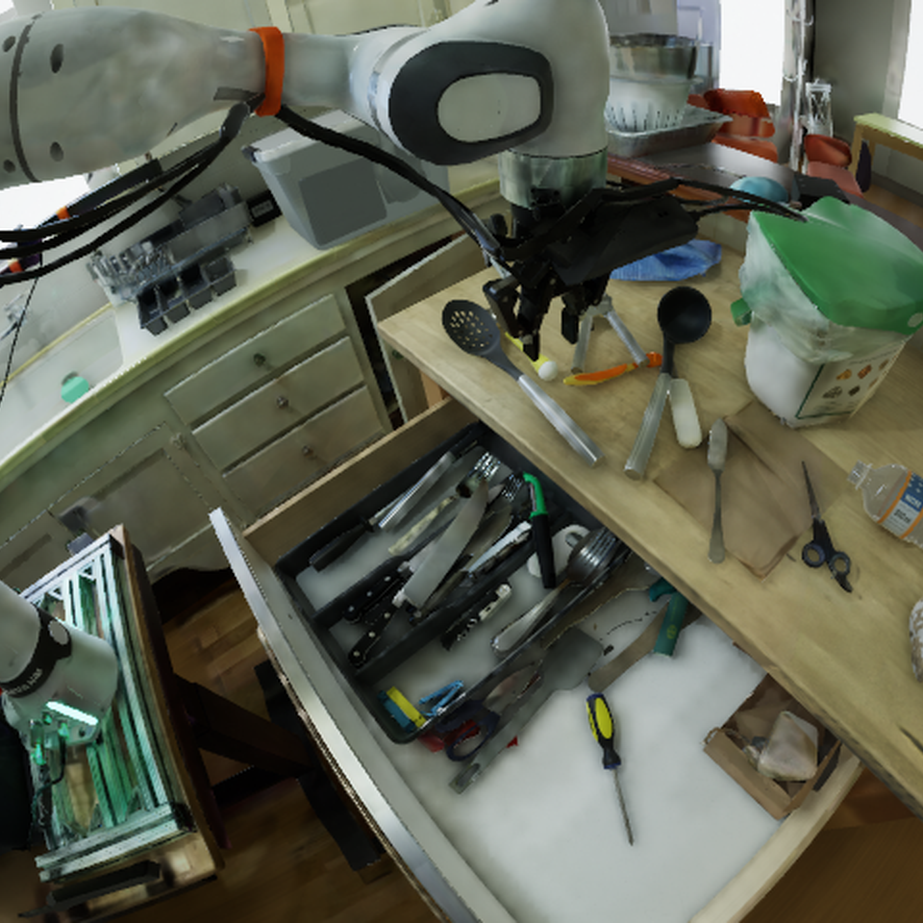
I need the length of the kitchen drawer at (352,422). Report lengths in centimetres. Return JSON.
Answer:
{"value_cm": 45.4}
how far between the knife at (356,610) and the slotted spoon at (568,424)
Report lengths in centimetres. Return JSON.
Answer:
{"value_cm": 37.6}
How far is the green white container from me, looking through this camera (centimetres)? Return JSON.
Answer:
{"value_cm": 37.4}
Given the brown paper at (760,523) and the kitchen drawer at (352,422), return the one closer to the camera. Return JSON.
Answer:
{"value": "brown paper"}
